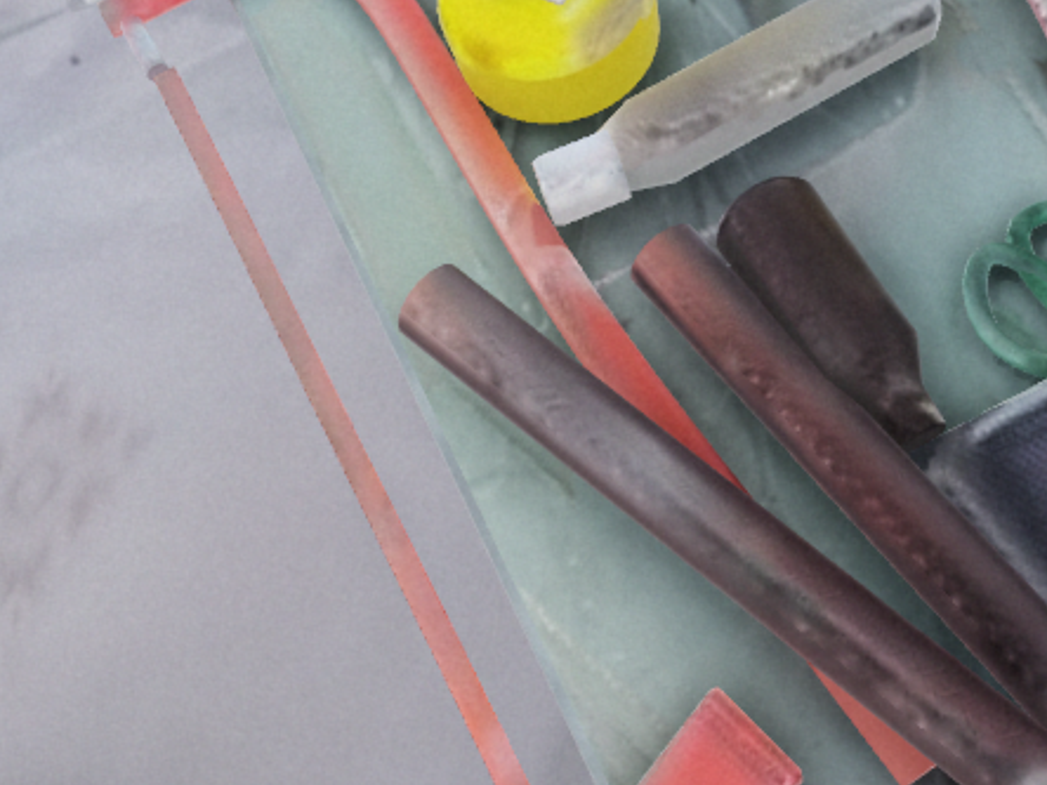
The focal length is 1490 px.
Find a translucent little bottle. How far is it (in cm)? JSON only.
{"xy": [696, 104], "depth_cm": 43.8}
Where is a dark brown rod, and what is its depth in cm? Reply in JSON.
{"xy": [687, 486], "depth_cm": 37.8}
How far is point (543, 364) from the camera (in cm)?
39.8
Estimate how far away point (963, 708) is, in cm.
34.7
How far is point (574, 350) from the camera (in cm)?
44.1
